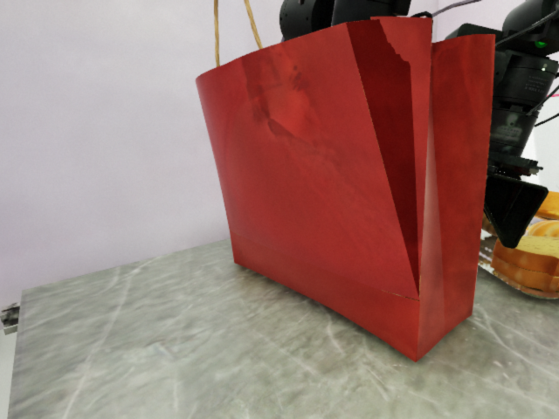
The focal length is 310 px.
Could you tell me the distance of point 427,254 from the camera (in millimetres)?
247

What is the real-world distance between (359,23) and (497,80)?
0.21 metres

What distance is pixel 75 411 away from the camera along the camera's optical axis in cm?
24.1

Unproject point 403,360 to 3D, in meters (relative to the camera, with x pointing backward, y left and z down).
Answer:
(-0.258, -0.108, 0.131)

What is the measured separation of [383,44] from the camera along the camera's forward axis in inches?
8.55

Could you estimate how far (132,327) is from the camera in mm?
346

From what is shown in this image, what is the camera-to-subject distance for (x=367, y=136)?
0.752ft

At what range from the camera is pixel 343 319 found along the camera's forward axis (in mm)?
327

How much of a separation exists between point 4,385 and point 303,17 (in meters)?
1.83

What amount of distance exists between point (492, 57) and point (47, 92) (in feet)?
1.84

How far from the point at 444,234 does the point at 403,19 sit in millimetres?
181

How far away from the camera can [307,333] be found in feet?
1.01

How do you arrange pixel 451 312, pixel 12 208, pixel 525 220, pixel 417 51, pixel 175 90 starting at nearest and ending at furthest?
pixel 417 51 < pixel 451 312 < pixel 525 220 < pixel 12 208 < pixel 175 90

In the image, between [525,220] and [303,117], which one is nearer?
[303,117]

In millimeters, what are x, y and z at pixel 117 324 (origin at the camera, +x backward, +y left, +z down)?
(-355, 178, 127)

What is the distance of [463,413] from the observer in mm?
205

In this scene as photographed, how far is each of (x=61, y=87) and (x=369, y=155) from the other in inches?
18.90

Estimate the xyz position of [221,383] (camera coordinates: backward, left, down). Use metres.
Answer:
(-0.254, 0.046, 0.141)

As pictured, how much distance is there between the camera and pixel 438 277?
26.9 cm

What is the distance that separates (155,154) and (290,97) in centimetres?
37.9

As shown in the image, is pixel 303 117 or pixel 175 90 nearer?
pixel 303 117

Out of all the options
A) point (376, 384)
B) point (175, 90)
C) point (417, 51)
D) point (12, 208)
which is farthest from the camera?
point (175, 90)

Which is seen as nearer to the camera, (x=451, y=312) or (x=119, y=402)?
(x=119, y=402)
